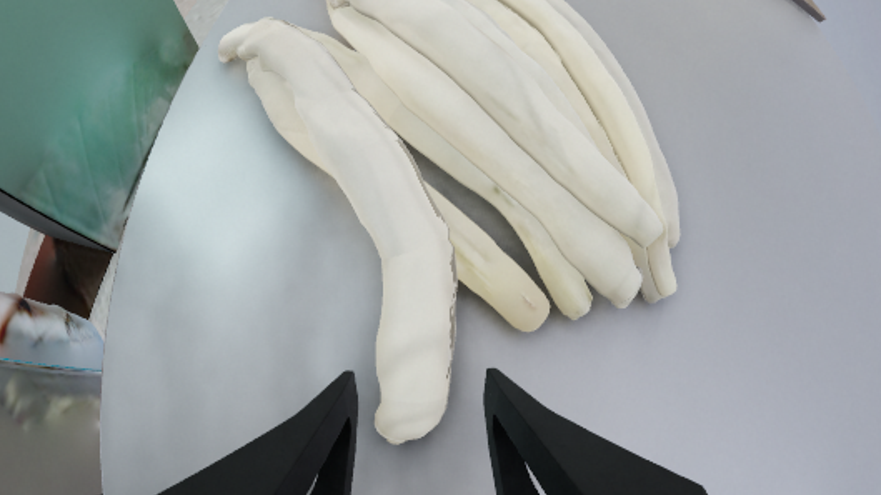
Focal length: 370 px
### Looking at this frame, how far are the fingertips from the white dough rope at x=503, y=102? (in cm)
14.5

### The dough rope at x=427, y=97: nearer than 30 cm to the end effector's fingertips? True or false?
true

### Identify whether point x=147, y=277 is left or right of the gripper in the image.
left

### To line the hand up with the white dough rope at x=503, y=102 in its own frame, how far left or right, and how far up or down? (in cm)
4.6 to the right and 8.6 up

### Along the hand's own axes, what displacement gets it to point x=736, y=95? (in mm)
356 to the right, 141 up and 229 forward

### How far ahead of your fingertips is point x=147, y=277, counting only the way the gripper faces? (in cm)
9.7

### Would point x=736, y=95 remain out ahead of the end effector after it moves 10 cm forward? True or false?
true

